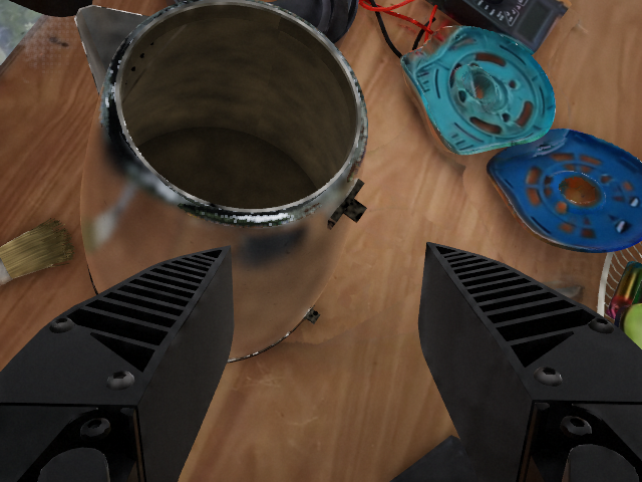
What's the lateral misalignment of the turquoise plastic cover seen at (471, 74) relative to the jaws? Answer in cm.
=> 12.7 cm to the right
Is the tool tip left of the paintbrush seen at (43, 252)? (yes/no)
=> No
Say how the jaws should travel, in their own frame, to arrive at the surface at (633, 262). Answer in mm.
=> 246 mm to the right; 103 mm down; 260 mm forward
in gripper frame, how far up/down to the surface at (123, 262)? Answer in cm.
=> 3.0 cm down
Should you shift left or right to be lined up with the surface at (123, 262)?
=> Left
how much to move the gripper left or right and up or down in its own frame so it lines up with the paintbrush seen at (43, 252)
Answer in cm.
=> 17.2 cm to the left; 6.0 cm down
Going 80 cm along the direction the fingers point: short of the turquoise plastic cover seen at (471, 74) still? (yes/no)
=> No
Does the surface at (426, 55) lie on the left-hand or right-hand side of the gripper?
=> Right
